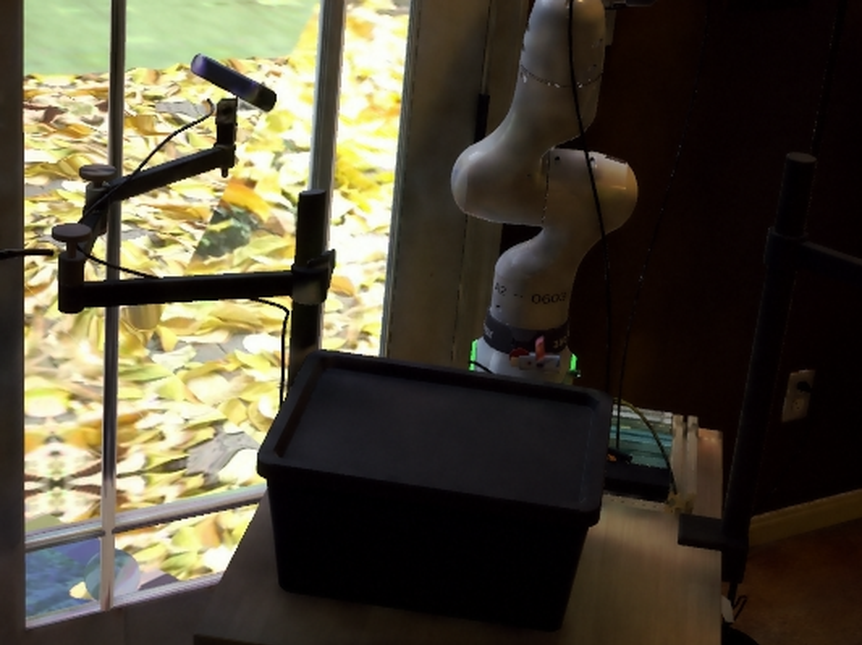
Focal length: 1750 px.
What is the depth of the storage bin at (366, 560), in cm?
209.1
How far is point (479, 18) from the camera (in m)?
2.860
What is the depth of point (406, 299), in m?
3.011
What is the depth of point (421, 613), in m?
2.121
